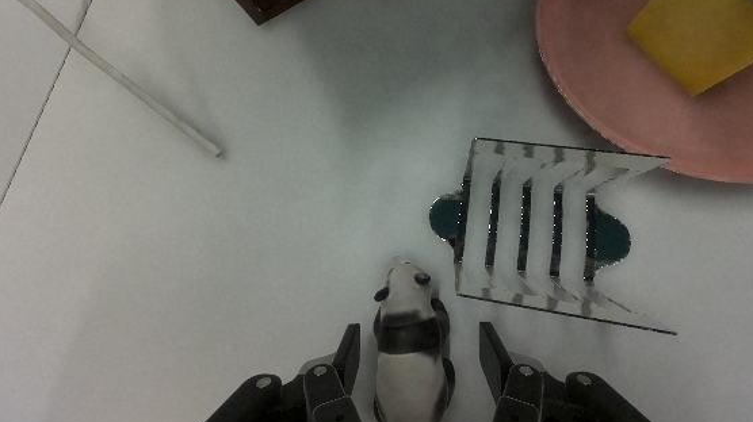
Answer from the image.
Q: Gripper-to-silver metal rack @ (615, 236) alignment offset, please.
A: right by 11.5 centimetres, up by 5.3 centimetres
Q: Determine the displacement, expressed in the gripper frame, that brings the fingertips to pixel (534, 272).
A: right by 6.9 centimetres, up by 3.0 centimetres, forward by 1.4 centimetres
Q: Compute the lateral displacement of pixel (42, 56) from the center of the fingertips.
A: left by 33.4 centimetres
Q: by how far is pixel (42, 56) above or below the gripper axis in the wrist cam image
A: up by 19.6 centimetres
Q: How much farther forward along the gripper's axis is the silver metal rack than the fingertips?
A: 0.9 centimetres
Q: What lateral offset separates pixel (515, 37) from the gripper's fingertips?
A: right by 7.1 centimetres
